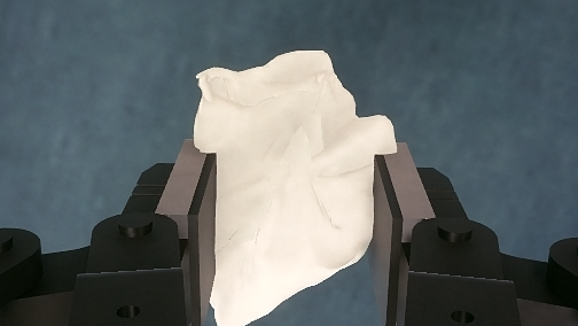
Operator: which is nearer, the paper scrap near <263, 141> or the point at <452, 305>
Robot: The point at <452, 305> is the nearer one.
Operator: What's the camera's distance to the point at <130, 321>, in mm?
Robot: 85mm from the camera.
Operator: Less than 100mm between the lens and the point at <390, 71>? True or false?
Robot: False
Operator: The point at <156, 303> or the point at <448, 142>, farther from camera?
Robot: The point at <448, 142> is deeper.
